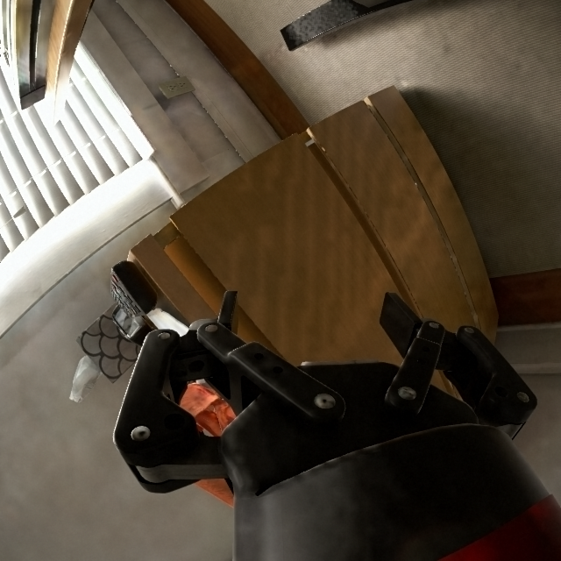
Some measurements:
Question: How far is pixel (x=436, y=168) from the black remote at (x=122, y=281)?
Answer: approx. 69.9 centimeters

Question: For this image, is the camera closer to the tissue at (x=88, y=371) or not, when compared with the black remote at (x=122, y=281)? True or false?
Answer: false

Question: So which is further, pixel (x=436, y=168) or the dresser drawer at (x=387, y=197)?
Answer: pixel (x=436, y=168)

Question: dist the tissue at (x=88, y=371) to the dresser drawer at (x=387, y=197)?
Answer: approx. 63.0 centimeters

Question: Which is the far one, pixel (x=301, y=458) or pixel (x=102, y=308)?
Answer: pixel (x=102, y=308)

Question: Would you say pixel (x=445, y=207) sits under 40 centimeters away from the camera? True or false?
Answer: false

